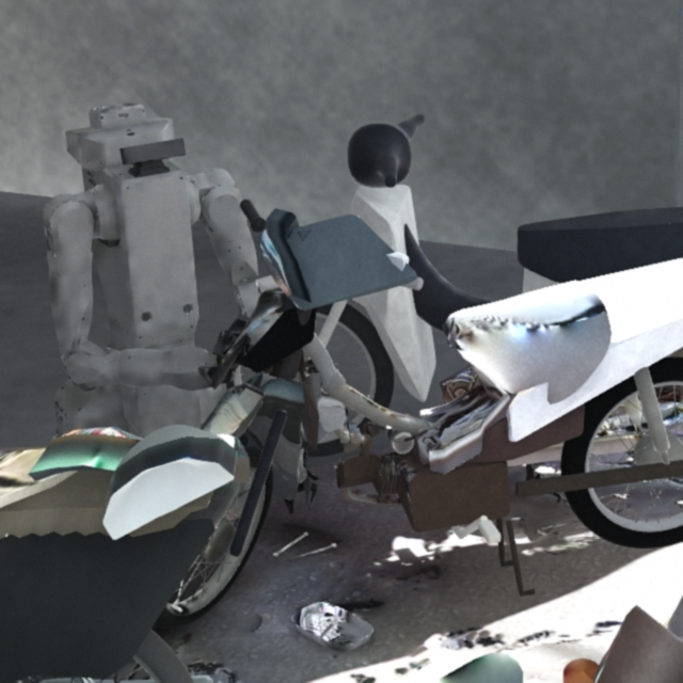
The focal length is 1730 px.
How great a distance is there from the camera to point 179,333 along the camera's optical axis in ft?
15.734

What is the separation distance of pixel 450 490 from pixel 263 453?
1.658 ft

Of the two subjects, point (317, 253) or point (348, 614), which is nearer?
point (317, 253)

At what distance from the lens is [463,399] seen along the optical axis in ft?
14.959

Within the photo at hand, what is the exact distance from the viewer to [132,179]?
179.42 inches

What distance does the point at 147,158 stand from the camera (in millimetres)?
4512

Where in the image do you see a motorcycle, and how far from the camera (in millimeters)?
(535, 368), 4393 millimeters

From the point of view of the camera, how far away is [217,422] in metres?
4.223

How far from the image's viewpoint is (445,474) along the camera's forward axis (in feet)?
14.658

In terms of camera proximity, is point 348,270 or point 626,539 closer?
point 348,270

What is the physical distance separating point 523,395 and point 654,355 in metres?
0.364

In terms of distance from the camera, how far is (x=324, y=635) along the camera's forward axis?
4.460 m

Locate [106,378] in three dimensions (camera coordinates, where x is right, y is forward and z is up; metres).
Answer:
(-0.642, 4.722, -0.100)

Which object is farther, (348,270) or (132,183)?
(132,183)

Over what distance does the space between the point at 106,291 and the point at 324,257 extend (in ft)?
3.083

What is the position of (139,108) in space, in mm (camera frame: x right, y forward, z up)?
(-553, 4739, 638)

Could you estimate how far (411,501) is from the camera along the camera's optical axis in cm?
446.5

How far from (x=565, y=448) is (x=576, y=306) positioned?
44.1cm
